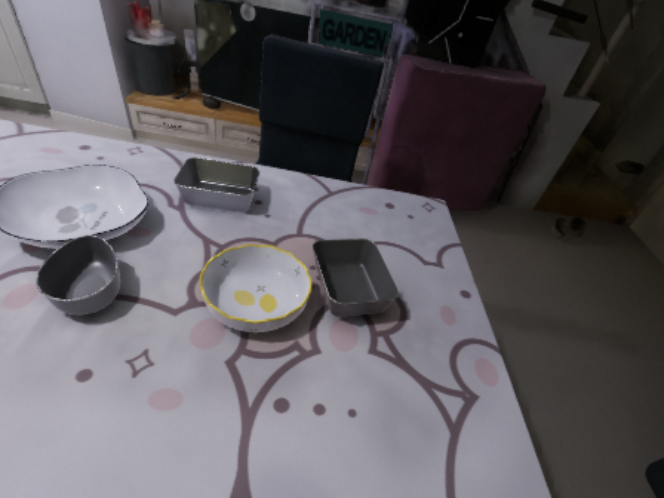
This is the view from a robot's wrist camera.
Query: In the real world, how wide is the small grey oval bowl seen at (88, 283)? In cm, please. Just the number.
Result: 10.2
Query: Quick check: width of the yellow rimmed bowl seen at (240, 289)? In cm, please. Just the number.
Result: 14.3
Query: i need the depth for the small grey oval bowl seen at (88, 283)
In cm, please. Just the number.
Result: 47.8
